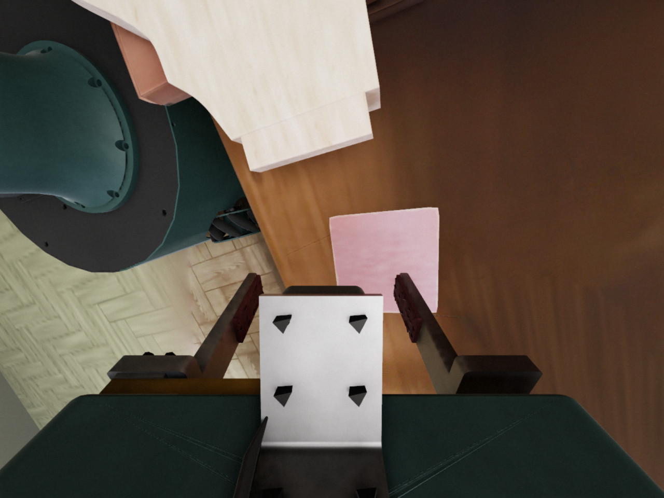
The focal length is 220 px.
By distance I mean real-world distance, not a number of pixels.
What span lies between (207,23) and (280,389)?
0.566 feet

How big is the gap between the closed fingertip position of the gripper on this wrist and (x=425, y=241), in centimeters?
9.6

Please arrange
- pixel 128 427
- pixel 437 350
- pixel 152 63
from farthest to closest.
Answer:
1. pixel 152 63
2. pixel 437 350
3. pixel 128 427

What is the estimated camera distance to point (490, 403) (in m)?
0.06

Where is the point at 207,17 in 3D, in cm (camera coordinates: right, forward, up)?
(-6.5, 11.5, 12.1)

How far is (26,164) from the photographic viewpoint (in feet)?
0.90

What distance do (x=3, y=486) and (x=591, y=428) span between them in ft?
0.44

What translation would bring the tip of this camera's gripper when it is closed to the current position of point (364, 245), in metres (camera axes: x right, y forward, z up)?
(0.032, 0.053, 0.027)

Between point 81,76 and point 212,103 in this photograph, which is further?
point 81,76

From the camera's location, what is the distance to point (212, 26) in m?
0.12

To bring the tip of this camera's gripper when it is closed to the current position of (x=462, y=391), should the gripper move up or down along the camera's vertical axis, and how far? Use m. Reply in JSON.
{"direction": "down", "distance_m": 0.026}

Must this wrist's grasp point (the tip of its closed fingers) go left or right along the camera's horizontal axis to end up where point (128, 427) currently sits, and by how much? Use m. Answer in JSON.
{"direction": "left", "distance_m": 0.049}

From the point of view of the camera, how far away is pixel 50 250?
46.4cm

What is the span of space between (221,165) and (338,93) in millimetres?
403

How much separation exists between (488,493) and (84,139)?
50.5 centimetres

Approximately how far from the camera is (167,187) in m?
0.36

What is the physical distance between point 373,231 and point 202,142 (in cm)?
36.5

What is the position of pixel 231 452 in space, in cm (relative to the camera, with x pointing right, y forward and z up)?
(-2.4, 5.1, -4.7)

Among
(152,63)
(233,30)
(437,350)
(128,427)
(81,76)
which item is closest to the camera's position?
(128,427)

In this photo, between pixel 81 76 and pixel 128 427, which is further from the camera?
pixel 81 76

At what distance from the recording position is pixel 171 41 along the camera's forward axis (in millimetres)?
122

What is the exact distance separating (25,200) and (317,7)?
678 millimetres

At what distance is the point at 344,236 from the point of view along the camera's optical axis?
0.20 metres

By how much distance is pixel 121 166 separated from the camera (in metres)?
0.35

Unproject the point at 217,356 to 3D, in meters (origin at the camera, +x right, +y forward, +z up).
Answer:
(-0.048, 0.093, -0.045)

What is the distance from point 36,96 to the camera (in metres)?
0.27
